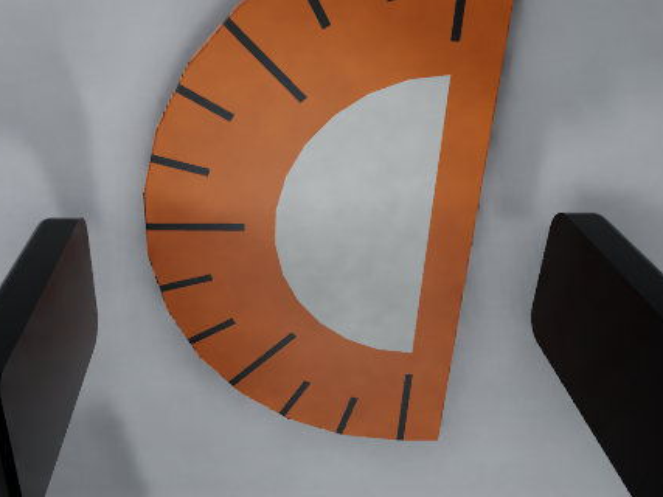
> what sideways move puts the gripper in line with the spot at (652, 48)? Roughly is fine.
5 centimeters to the right
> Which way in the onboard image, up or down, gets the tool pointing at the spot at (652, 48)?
up
